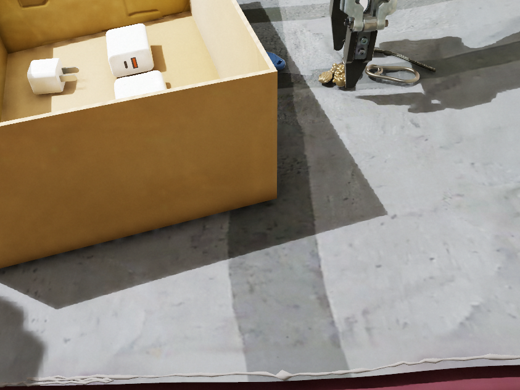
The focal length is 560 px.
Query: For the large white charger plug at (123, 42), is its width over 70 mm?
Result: no
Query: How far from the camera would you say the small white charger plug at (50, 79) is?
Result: about 517 mm
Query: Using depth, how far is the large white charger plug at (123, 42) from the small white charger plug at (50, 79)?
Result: about 76 mm
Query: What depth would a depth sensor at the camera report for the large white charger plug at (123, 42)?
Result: about 530 mm
